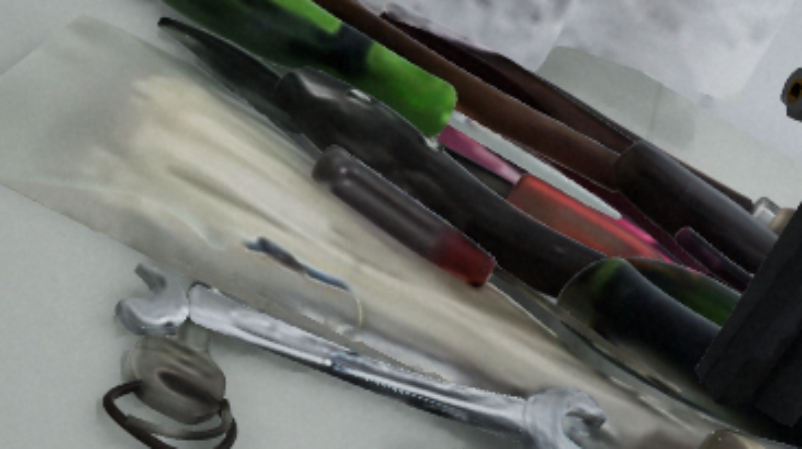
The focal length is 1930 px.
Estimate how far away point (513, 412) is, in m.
0.438
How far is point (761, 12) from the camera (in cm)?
61.9
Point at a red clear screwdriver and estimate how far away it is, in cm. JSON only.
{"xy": [474, 259], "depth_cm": 47.0}
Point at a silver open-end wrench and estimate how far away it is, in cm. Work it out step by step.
Location: (158, 309)
Opposite edges: (150, 295), (564, 429)
Span in the image = sqrt((564 - 150)^2 + (429 - 295)^2) = 435 px
Physical span: about 9.9 cm
Depth = focal length * physical span / span in the image = 1930 * 9.9 / 435 = 43.9 cm
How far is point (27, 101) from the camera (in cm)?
44.8
